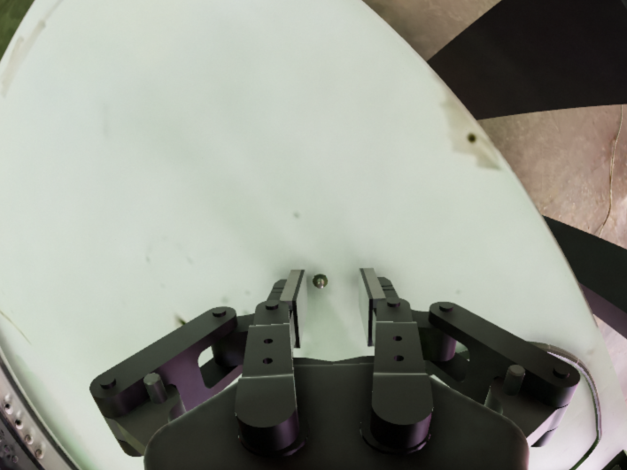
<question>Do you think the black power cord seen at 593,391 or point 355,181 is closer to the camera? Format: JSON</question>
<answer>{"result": "point 355,181"}</answer>
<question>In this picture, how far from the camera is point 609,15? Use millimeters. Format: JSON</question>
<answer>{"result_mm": 120}</answer>
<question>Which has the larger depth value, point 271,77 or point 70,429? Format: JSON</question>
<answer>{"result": "point 70,429"}</answer>
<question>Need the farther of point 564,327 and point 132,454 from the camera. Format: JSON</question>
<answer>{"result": "point 564,327"}</answer>
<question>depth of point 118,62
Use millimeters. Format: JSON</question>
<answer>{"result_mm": 135}</answer>
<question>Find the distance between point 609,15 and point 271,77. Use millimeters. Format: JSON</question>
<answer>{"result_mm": 254}</answer>
